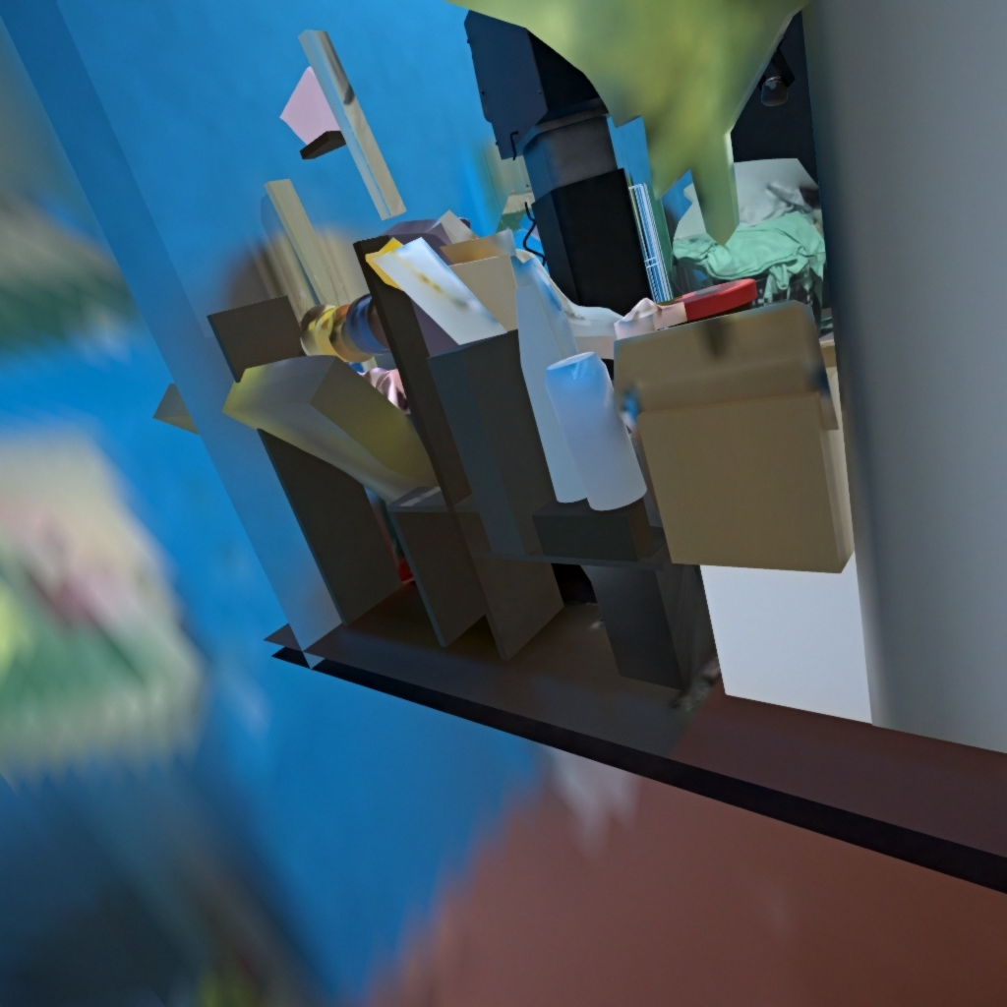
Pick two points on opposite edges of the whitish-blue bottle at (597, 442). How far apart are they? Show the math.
Actual size ≈ 21.7 cm
Endpoints: (569, 357), (619, 507)
Size in pixels = √((619 - 569)² + (507 - 357)²) = 158 px
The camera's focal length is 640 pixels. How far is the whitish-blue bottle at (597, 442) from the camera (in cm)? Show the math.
Distance = focal length × actual size / size in pixels = 640 × 21.7 / 158 = 87.9 cm
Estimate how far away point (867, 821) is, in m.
0.738
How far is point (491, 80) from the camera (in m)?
1.283
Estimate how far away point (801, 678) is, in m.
0.838
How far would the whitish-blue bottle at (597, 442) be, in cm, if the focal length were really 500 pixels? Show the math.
Distance = focal length × actual size / size in pixels = 500 × 21.7 / 158 = 68.7 cm
